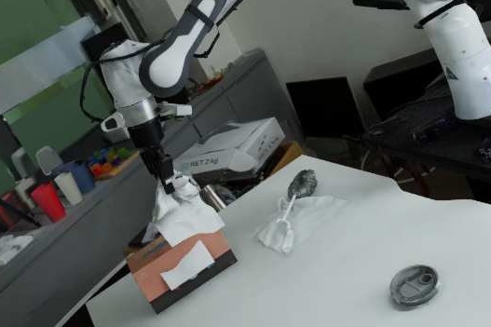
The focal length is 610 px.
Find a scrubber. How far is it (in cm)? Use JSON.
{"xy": [305, 183], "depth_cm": 164.0}
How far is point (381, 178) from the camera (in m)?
1.54
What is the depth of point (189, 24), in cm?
123.3
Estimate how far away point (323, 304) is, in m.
1.19
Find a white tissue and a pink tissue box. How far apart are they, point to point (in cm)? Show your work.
White tissue: at (183, 218), depth ≈ 140.3 cm
Pink tissue box: at (141, 266), depth ≈ 147.0 cm
Offset across the image ≈ 16.4 cm
Depth offset = 147.0 - 140.3 = 6.7 cm
Total distance = sqrt(offset across the image^2 + depth offset^2) = sqrt(16.4^2 + 6.7^2) = 17.7 cm
